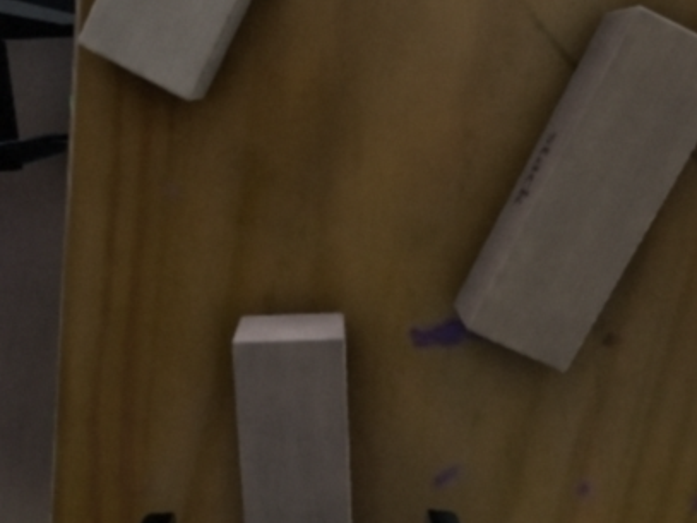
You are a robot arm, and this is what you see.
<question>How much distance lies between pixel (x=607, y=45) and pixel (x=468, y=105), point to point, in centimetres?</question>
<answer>About 3.1 cm.</answer>
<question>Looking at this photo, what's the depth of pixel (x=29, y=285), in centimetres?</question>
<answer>About 117.9 cm.</answer>
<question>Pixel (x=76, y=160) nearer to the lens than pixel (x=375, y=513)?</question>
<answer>Yes.</answer>
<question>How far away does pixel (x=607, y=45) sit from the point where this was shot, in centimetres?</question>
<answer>About 12.3 cm.</answer>
